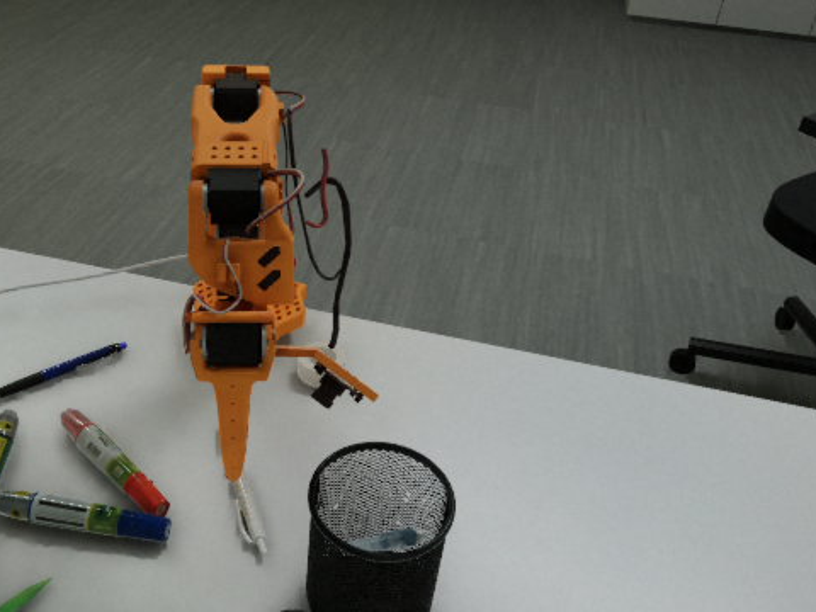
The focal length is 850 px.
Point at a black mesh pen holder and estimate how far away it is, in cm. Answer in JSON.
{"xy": [415, 592], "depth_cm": 51.3}
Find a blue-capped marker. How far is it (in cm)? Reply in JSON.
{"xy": [73, 517], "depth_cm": 59.9}
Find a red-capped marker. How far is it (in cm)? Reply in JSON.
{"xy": [97, 446], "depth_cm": 65.1}
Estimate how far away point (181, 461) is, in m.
0.670
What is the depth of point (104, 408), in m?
0.715
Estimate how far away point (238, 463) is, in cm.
48.9
